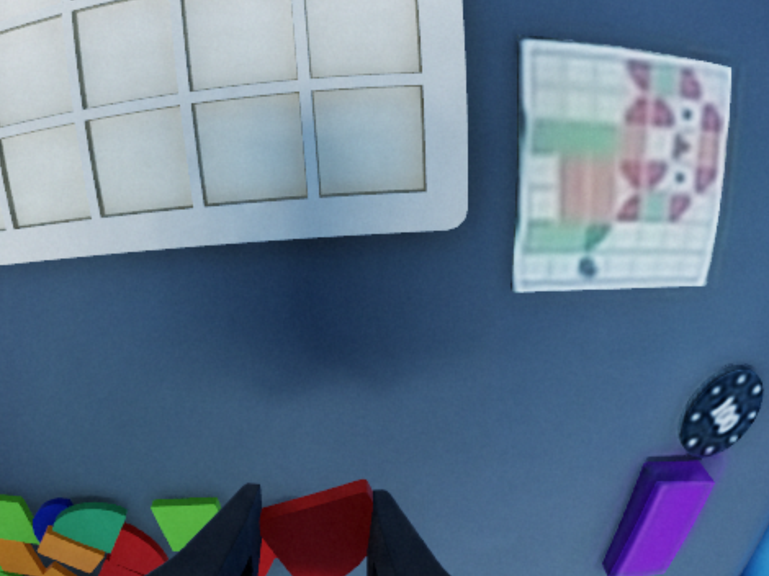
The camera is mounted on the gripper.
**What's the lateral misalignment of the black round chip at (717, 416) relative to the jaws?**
14.3 centimetres right.

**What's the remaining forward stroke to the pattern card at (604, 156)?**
5.2 centimetres more.

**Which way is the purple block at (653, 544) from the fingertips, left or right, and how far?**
Estimate: 13.3 centimetres right.

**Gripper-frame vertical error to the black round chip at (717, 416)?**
It's 2.0 centimetres down.

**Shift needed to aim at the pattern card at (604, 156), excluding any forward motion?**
It needs 7.4 centimetres right and 6.7 centimetres up.

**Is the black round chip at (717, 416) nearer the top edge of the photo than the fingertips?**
Yes.

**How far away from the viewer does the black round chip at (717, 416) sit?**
15.7 centimetres from the camera.

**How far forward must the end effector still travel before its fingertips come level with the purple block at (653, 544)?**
4.6 centimetres ahead.

